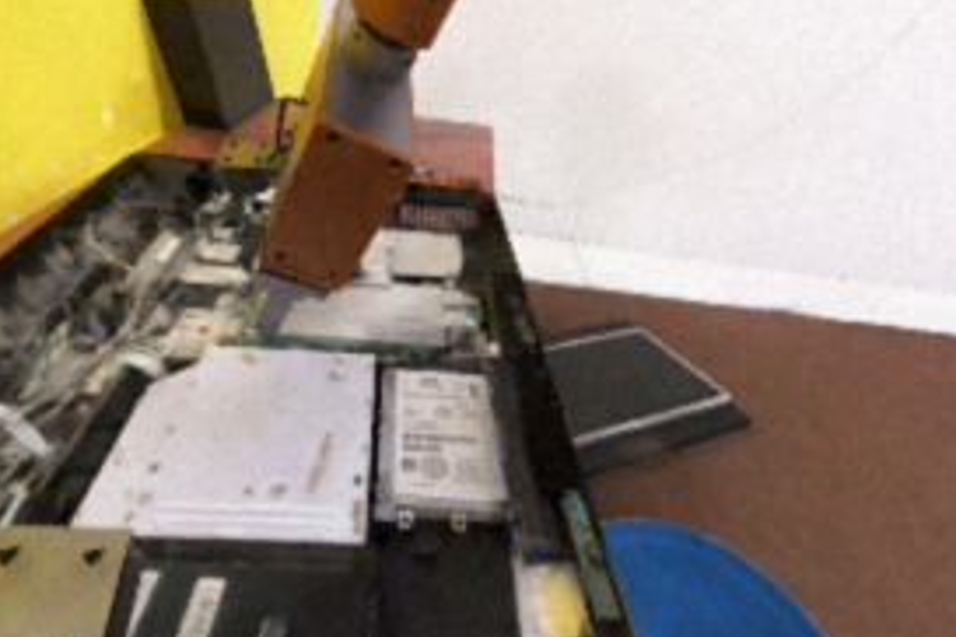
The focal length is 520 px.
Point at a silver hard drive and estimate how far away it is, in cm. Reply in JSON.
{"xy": [442, 435], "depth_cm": 29.2}
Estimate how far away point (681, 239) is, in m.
1.60
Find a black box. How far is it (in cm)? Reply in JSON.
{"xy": [222, 75], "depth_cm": 70.2}
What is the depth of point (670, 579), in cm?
53.6
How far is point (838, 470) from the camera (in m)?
0.97
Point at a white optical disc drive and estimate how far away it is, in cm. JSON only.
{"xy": [250, 425], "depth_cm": 28.1}
